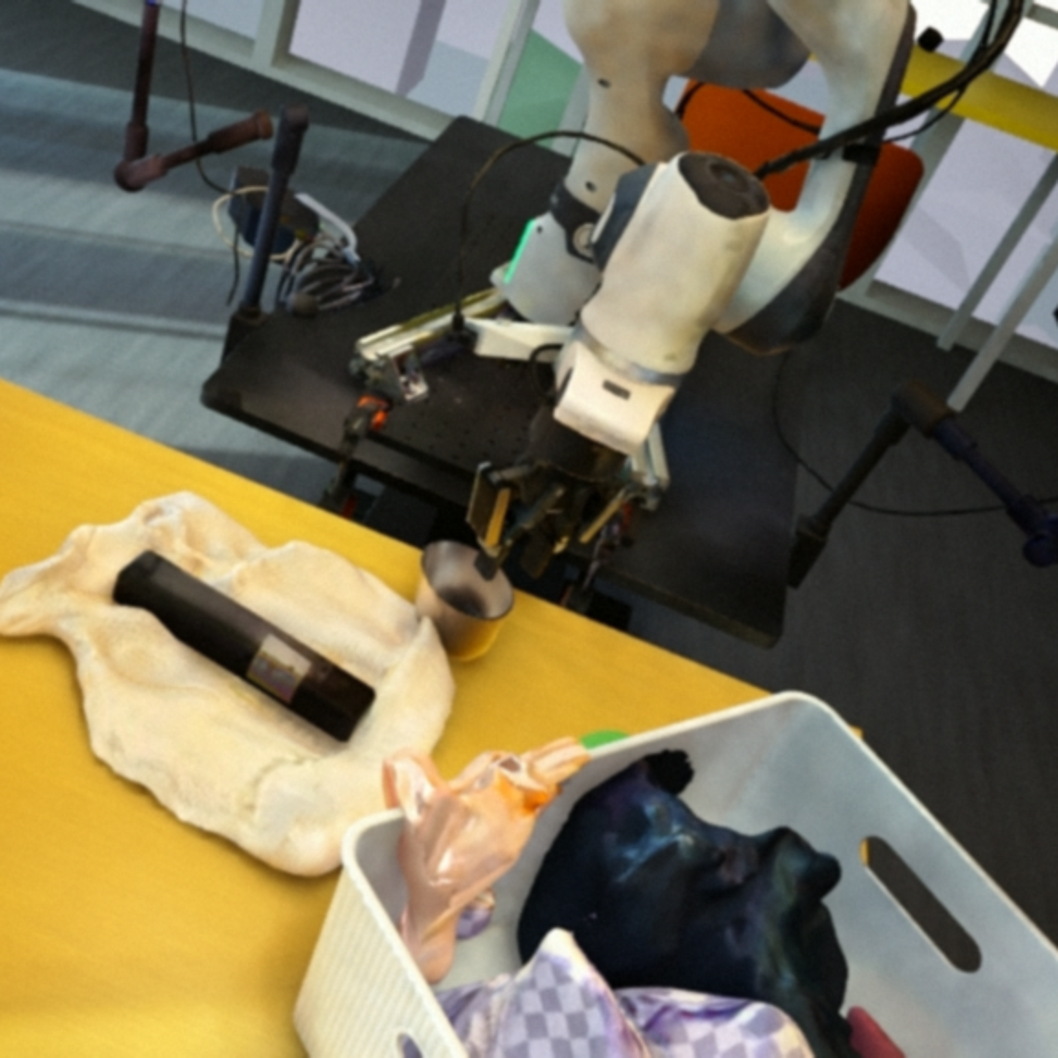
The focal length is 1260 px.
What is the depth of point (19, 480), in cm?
105.2
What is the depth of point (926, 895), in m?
2.01
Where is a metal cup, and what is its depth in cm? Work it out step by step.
Location: (450, 590)
Endpoints: (418, 577), (500, 626)
Apparent size = √((500 − 418)² + (626 − 577)²) = 96 px
Actual size ≈ 7.6 cm
Distance from the camera = focal length × actual size / apparent size = 1260 × 7.6 / 96 = 99.8 cm
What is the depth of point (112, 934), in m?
0.76
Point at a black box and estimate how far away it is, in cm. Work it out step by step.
Location: (208, 625)
Endpoints: (121, 568), (365, 719)
Apparent size = √((365 − 121)² + (719 − 568)²) = 287 px
Actual size ≈ 21.1 cm
Distance from the camera = focal length × actual size / apparent size = 1260 × 21.1 / 287 = 92.6 cm
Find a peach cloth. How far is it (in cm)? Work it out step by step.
Location: (476, 829)
Endpoints: (382, 782), (510, 867)
Apparent size = √((510 − 382)² + (867 − 782)²) = 154 px
Actual size ≈ 8.5 cm
Distance from the camera = focal length × actual size / apparent size = 1260 × 8.5 / 154 = 69.5 cm
